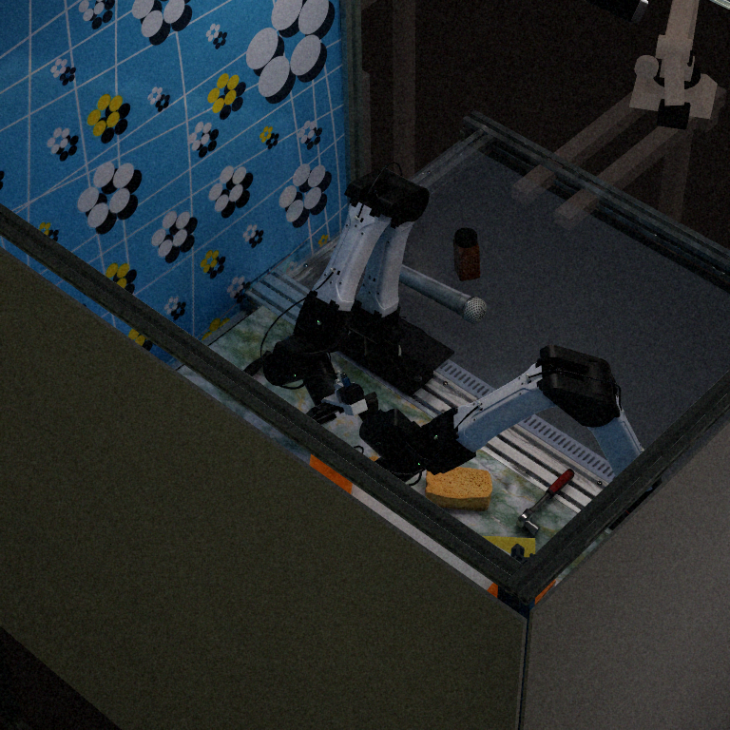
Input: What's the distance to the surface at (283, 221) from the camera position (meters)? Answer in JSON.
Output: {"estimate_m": 3.6}
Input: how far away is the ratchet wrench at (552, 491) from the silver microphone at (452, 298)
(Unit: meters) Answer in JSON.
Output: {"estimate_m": 0.5}
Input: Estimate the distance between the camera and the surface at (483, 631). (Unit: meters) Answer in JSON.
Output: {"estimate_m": 2.0}
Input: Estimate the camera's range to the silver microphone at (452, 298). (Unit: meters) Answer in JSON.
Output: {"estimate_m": 3.5}
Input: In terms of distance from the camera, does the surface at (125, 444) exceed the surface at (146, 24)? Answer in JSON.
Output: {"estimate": false}
